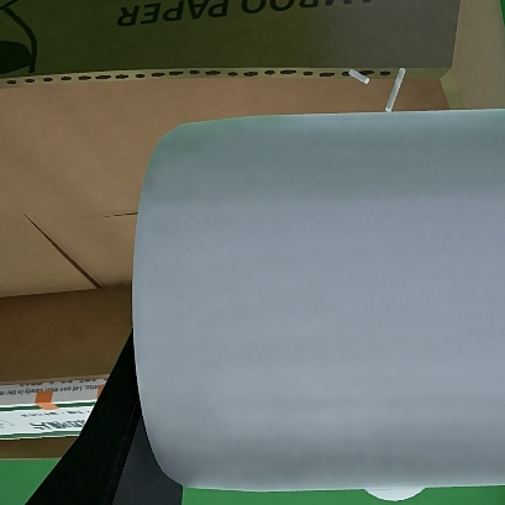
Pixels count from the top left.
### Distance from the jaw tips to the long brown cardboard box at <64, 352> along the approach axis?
Approximately 0.250 m.

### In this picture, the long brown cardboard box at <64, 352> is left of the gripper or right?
Left.

